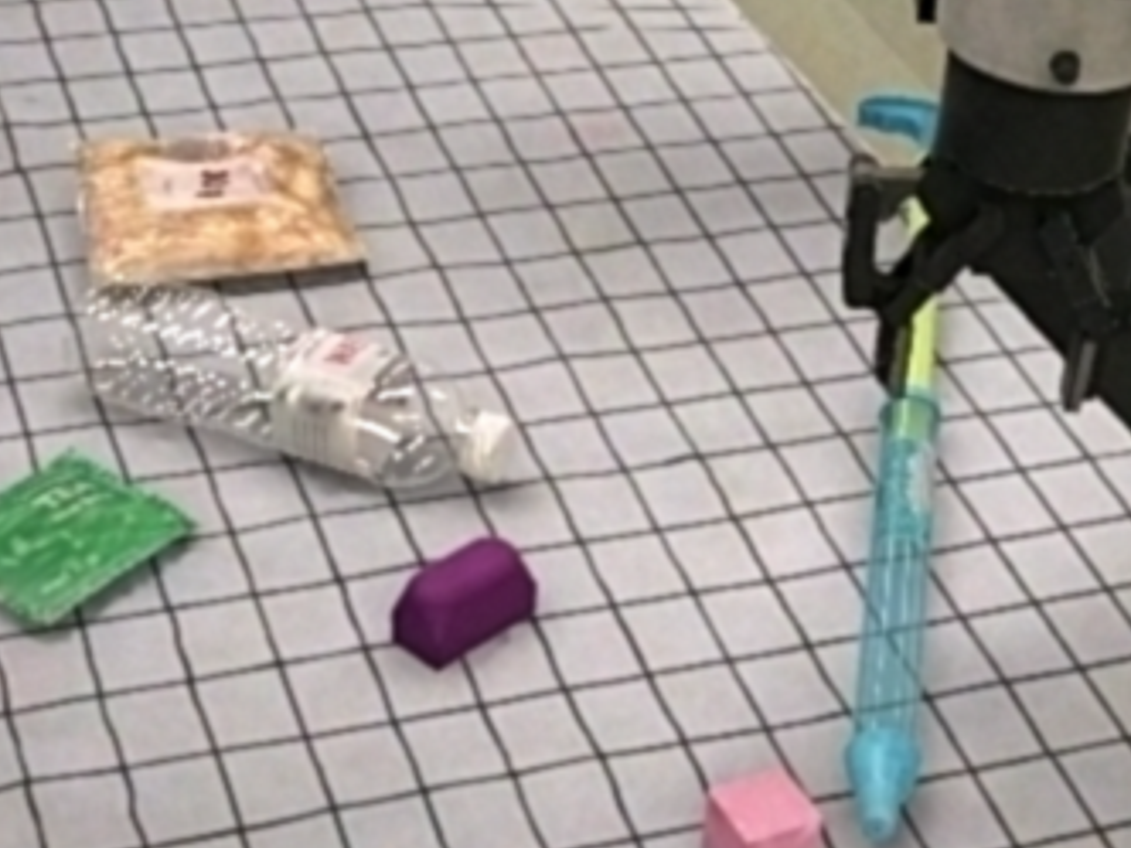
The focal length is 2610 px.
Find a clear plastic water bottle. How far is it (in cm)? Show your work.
Location: (131, 366)
Edges: (64, 317), (466, 440)
Apparent span = √((466 - 64)² + (440 - 317)²) = 420 px
Real span ≈ 20.3 cm
Distance from the camera = focal length × real span / apparent span = 2610 × 20.3 / 420 = 126.2 cm
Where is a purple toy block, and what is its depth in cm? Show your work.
Location: (441, 614)
Edges: (392, 643), (523, 563)
Apparent span = √((523 - 392)² + (643 - 563)²) = 153 px
Real span ≈ 6.8 cm
Distance from the camera = focal length × real span / apparent span = 2610 × 6.8 / 153 = 116.0 cm
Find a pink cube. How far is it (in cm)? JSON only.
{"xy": [751, 836], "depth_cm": 103.1}
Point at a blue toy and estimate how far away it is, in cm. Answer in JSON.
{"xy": [884, 750], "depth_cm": 108.0}
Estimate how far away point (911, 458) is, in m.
1.240
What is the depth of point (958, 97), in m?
0.993
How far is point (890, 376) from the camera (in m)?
1.088
